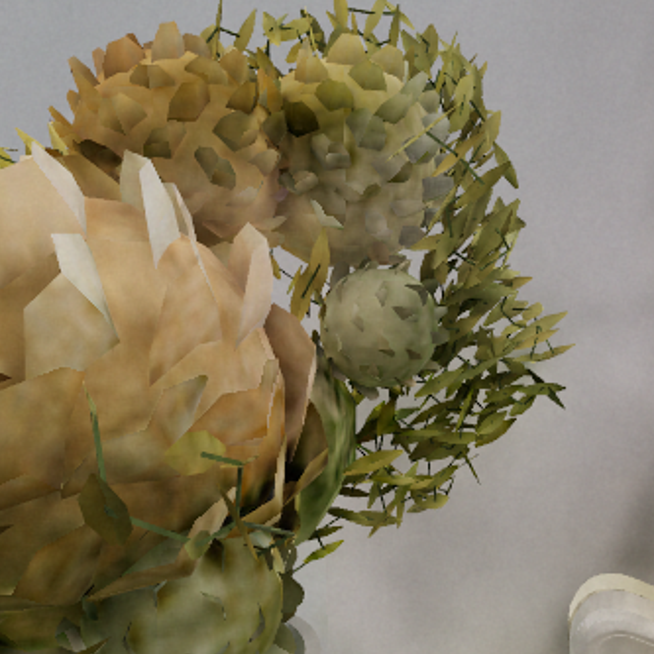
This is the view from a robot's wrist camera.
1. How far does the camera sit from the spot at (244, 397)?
7.7 cm
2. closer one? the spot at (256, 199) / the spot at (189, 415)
the spot at (189, 415)
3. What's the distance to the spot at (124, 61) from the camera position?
11.4 cm
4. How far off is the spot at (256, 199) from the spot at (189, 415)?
5.5 cm
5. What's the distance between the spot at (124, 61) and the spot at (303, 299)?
5.1 cm
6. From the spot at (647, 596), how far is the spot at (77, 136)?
28.3 cm
